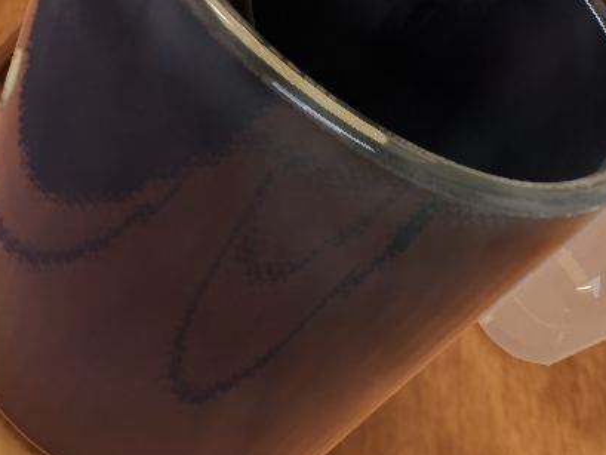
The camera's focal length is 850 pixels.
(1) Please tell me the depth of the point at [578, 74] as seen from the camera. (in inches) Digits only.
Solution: 5.2
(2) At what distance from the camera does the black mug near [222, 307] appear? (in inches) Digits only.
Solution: 4.1
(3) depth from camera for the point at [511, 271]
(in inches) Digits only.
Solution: 4.1
